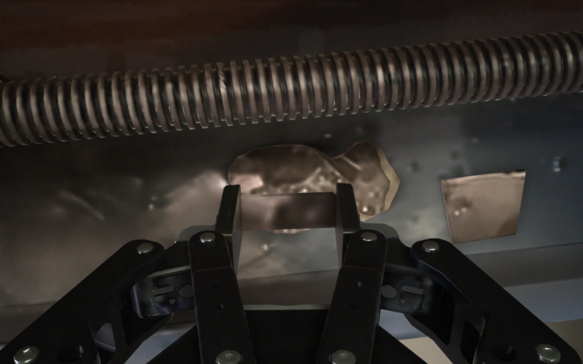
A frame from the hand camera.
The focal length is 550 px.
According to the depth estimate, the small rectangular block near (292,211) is 0.213 metres from the camera.
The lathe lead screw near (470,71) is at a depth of 0.253 metres.
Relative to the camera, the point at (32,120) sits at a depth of 0.245 metres.
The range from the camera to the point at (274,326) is 0.139 metres.
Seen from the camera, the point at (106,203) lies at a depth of 0.418 metres.
